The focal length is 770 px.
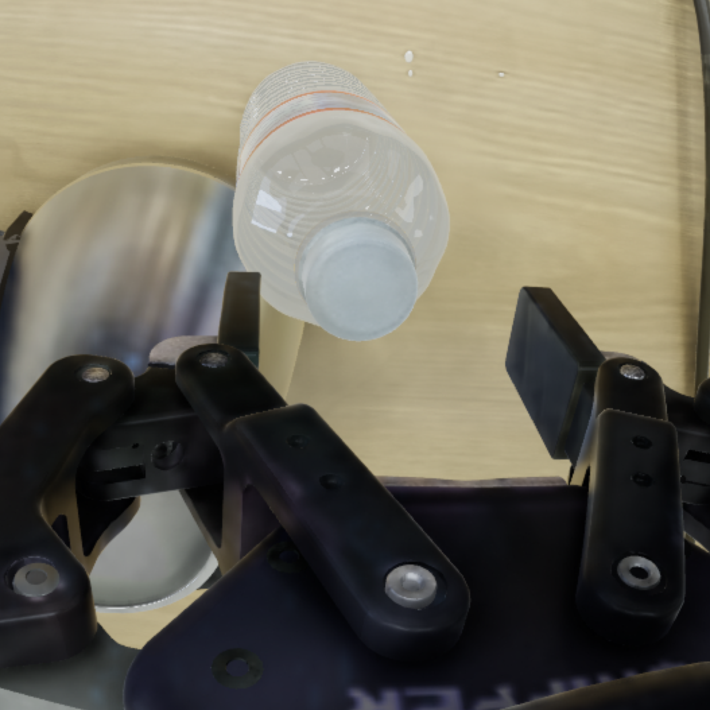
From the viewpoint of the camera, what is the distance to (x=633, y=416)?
0.353ft

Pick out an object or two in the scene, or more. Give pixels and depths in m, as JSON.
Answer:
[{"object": "clear water bottle", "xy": [298, 159], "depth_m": 0.197}]

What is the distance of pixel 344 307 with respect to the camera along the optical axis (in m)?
0.179

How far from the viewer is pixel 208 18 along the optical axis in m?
0.317

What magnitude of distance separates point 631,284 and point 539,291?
26.9 cm

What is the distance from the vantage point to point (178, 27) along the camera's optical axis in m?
0.317

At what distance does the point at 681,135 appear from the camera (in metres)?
0.369

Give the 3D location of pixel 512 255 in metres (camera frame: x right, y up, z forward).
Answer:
(0.082, 0.051, 0.391)

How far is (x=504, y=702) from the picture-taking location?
0.070m

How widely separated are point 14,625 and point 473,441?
0.390 m

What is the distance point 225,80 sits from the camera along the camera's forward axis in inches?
13.05

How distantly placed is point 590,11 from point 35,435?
33.5 cm

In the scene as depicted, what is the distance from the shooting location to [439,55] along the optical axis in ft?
1.107

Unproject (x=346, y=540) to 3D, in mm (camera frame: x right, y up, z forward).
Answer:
(-1, -20, 81)
